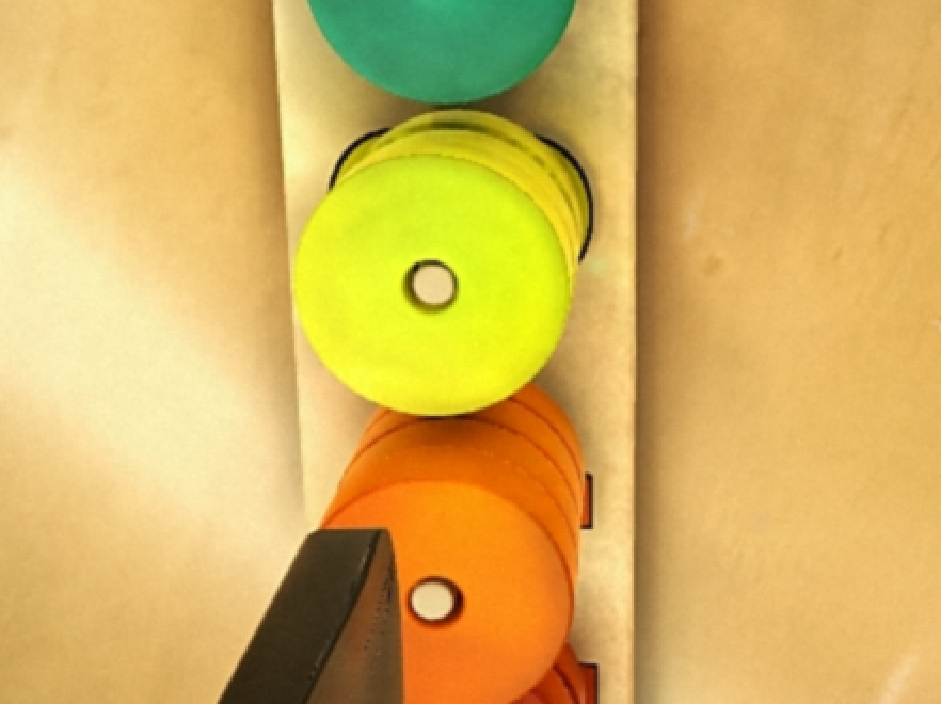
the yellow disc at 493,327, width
approximately 1.5 inches
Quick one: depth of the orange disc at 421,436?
approximately 7.7 inches
